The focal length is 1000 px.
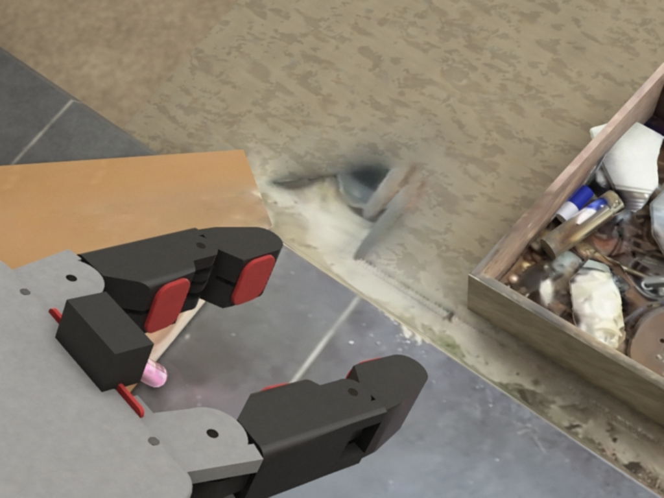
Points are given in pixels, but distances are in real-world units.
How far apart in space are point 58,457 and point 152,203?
28.17 inches

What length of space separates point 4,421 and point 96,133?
0.782 m

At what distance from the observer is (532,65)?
3.772 ft

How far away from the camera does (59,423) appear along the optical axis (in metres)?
0.427

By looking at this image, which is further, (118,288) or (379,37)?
(379,37)

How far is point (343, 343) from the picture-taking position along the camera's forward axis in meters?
1.024

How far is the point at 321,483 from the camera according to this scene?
0.972 metres

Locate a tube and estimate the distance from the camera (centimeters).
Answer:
[579, 223], 100.9 centimeters

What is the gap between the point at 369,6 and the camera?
1207mm

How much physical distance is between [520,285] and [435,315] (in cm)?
9.3

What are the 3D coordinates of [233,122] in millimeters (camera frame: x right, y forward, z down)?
(-115, 1166, -148)

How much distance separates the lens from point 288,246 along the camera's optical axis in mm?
1079

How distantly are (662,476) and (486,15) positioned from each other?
1.840ft

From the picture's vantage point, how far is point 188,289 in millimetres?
571

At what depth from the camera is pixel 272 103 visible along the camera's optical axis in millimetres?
1170

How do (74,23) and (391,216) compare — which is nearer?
(391,216)

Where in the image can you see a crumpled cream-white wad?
(603, 296)

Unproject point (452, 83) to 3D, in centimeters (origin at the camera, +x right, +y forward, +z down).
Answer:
(13.9, 115.2, -19.0)

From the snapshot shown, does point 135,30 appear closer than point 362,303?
No

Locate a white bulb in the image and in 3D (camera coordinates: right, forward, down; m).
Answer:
[627,161], at (0.305, 1.033, -0.090)
